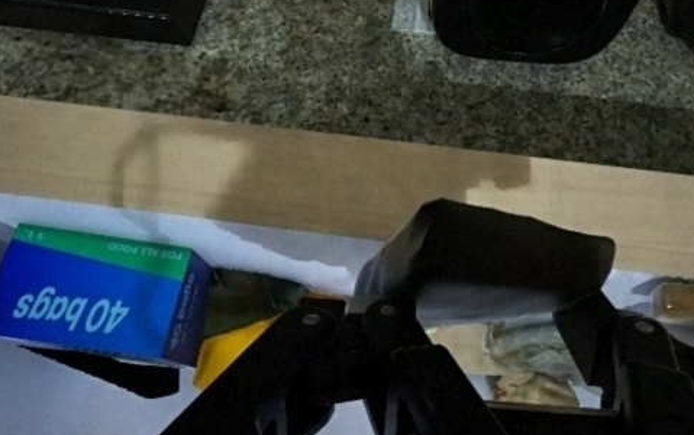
The nearer to the camera, of the blue box at (139, 292) and the spot at pixel (191, 364), is the blue box at (139, 292).
Of the spot at pixel (316, 97) and the spot at pixel (519, 245), the camera is closer to the spot at pixel (519, 245).
In camera coordinates, the spot at pixel (665, 42) has a depth of 63.8cm.
